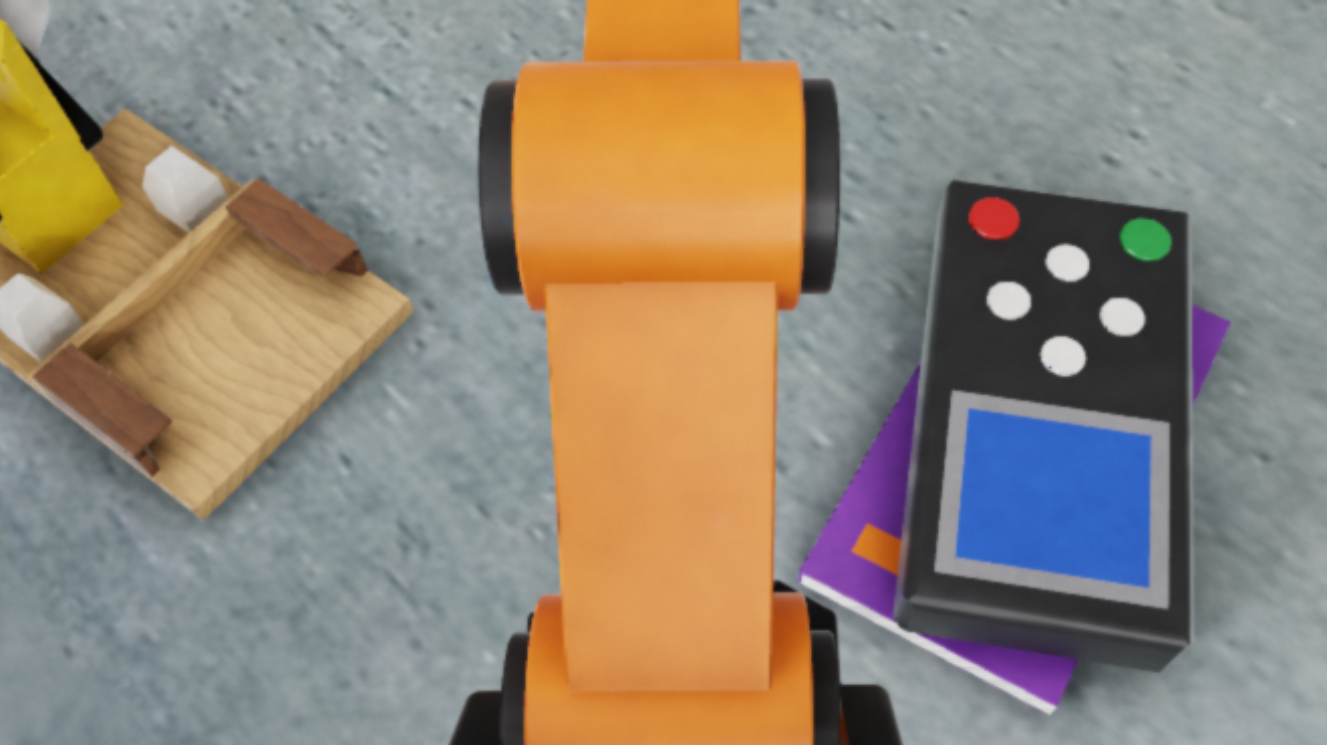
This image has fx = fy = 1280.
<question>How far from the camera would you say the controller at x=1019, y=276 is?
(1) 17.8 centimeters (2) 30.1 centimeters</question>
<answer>2</answer>
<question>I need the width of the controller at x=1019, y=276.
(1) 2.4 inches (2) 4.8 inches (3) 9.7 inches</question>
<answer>1</answer>
